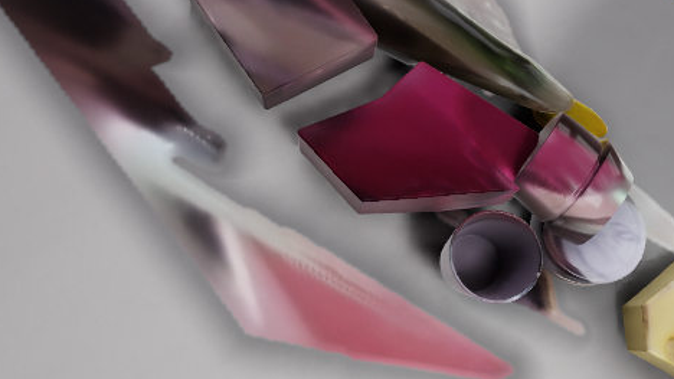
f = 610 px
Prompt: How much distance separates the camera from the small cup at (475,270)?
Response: The camera is separated from the small cup at (475,270) by 270 mm.

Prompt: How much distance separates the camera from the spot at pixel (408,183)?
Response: The camera is separated from the spot at pixel (408,183) by 251 mm.

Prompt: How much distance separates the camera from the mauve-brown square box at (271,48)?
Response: The camera is separated from the mauve-brown square box at (271,48) by 271 mm.

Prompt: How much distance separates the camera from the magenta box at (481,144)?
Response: The camera is separated from the magenta box at (481,144) by 256 mm.

